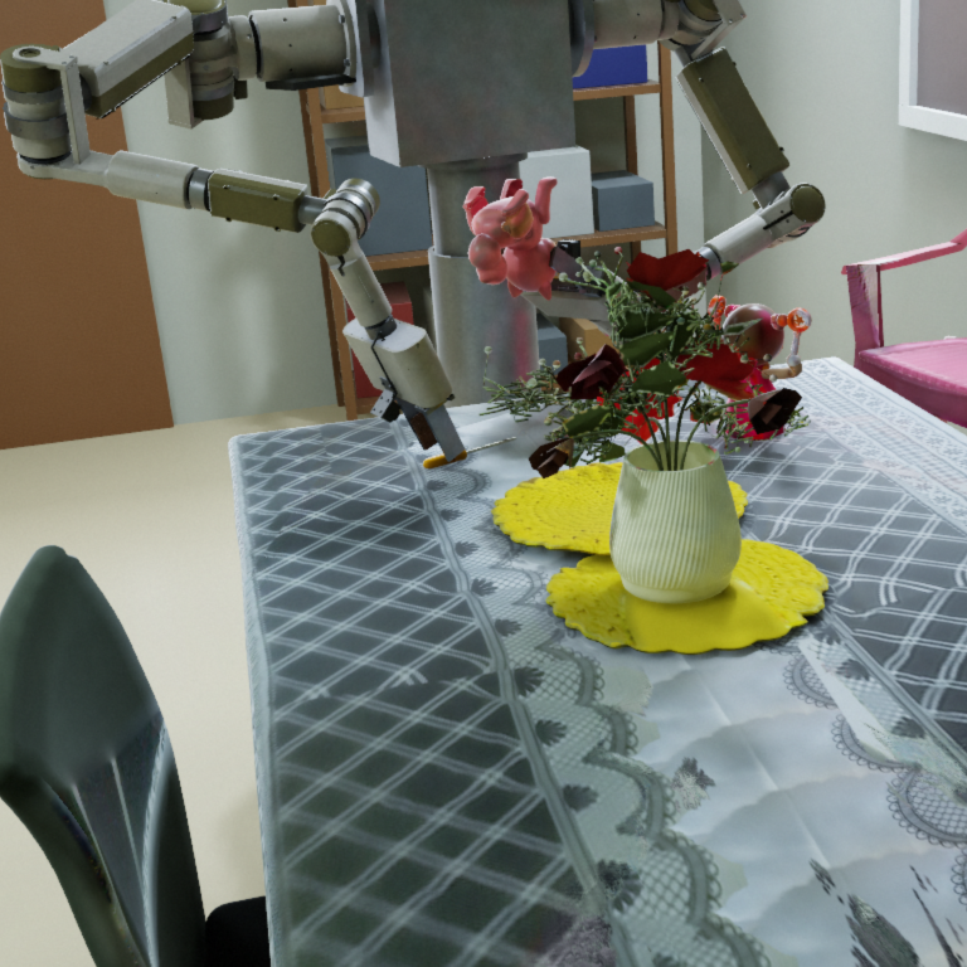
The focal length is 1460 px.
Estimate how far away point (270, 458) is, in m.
1.88
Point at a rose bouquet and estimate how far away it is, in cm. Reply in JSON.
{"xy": [640, 393], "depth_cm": 136.2}
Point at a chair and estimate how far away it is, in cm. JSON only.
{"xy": [112, 744], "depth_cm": 123.5}
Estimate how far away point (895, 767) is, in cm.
110.9
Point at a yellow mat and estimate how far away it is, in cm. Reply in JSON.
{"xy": [749, 602], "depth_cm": 137.7}
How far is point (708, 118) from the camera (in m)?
2.28
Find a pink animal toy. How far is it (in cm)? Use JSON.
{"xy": [529, 267], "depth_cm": 181.2}
